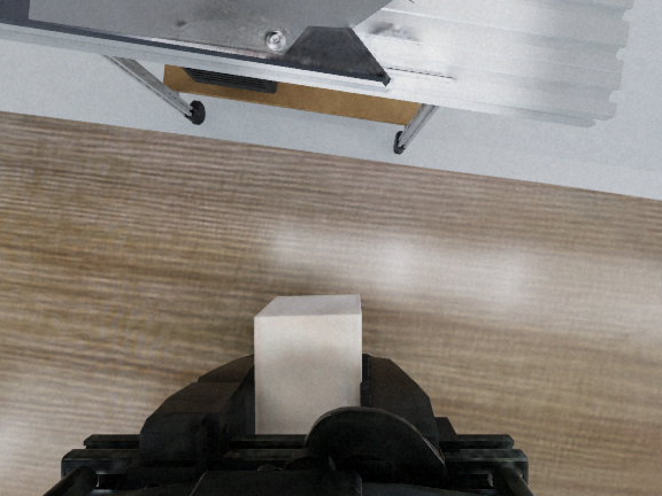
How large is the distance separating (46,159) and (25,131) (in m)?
0.015

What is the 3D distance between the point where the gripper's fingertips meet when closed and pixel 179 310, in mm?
81

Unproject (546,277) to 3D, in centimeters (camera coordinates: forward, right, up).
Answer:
(16.5, 10.3, -1.4)

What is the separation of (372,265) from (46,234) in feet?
0.493

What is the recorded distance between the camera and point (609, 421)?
16.8 centimetres

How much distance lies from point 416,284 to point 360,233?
36 mm

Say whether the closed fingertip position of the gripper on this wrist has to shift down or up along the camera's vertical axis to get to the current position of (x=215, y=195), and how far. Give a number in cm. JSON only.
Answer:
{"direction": "up", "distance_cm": 7.2}

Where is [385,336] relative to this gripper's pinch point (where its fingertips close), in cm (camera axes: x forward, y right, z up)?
(4.3, 3.1, 0.6)

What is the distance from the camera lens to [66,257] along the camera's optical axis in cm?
17.1

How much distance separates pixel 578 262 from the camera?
0.164 m

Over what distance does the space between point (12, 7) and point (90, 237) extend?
104mm

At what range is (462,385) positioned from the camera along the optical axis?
0.169 meters

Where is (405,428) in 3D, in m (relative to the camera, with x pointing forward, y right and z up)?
(0.068, 0.014, -0.035)

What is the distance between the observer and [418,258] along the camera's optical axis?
0.166 m

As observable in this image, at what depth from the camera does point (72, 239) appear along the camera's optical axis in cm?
17.0

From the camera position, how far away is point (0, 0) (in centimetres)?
16.4

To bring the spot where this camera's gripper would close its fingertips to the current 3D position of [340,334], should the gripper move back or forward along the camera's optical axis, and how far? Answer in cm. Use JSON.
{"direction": "back", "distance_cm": 2.8}

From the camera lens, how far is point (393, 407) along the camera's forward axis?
8.2cm

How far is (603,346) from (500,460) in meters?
0.131

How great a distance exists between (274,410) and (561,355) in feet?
0.470

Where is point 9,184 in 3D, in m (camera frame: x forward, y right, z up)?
(0.170, -0.145, 0.029)

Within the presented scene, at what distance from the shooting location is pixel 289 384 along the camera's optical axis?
0.327 feet
